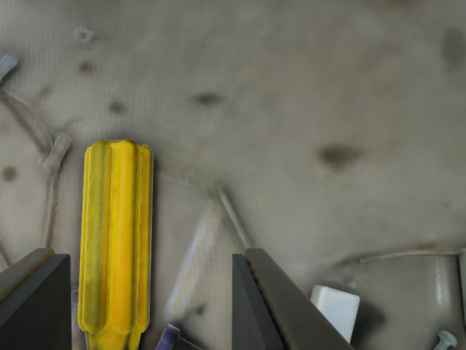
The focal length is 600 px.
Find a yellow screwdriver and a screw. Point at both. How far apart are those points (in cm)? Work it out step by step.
Yellow screwdriver: at (118, 304), depth ≈ 14.7 cm
Screw: at (450, 340), depth ≈ 15.0 cm
Difference across the image ≈ 8.3 cm
Depth difference = 15.0 - 14.7 = 0.3 cm
Distance = √(difference across the image² + depth difference²) = √(8.3² + 0.3²) = 8.3 cm
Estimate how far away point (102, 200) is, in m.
0.152
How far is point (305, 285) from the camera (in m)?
0.160
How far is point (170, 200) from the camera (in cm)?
16.8
